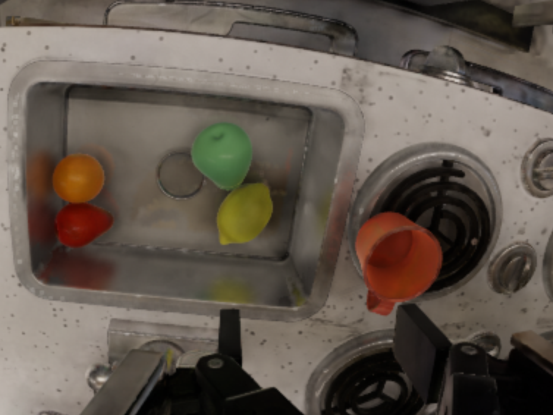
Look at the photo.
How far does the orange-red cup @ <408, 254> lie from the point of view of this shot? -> Approximately 0.332 meters
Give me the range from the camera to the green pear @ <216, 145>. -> Approximately 0.335 meters
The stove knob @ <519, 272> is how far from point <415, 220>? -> Approximately 0.125 meters
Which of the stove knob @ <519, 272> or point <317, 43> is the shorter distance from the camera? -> The stove knob @ <519, 272>
